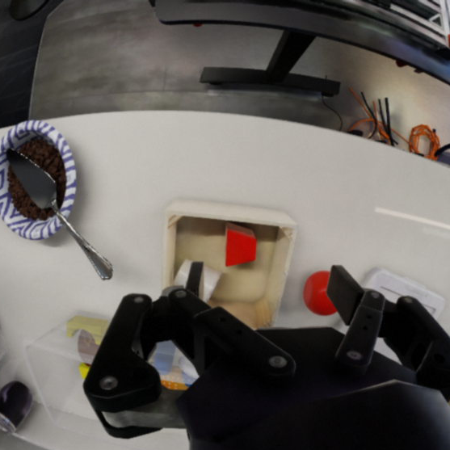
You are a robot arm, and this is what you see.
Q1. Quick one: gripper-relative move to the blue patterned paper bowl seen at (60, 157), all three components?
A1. Left by 0.227 m; up by 0.085 m; forward by 0.142 m

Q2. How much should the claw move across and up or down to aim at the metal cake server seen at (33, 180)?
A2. Left by 0.263 m; up by 0.061 m

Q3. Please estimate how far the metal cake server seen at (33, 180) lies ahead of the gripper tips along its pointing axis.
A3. 0.126 m

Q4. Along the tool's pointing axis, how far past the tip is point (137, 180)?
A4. 0.155 m

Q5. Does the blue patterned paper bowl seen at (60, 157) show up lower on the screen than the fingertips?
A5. No

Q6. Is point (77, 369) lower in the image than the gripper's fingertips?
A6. Yes

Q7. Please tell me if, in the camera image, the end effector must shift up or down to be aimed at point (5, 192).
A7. Up

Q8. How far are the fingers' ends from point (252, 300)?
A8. 0.185 m

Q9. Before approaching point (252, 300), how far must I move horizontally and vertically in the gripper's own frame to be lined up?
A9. Right by 0.013 m; down by 0.114 m

